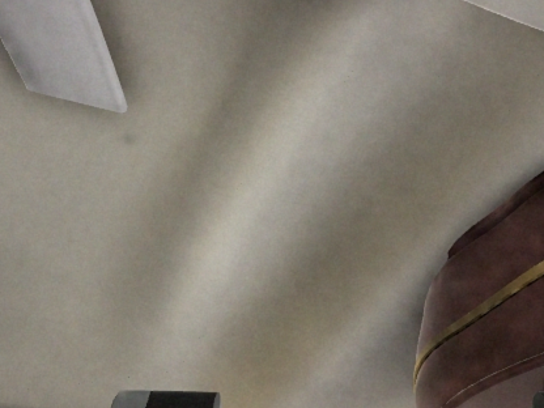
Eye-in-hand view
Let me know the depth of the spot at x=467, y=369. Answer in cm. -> 20.7 centimetres
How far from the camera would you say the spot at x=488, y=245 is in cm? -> 21.9 centimetres
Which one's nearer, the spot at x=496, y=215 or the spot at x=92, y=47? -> The spot at x=92, y=47
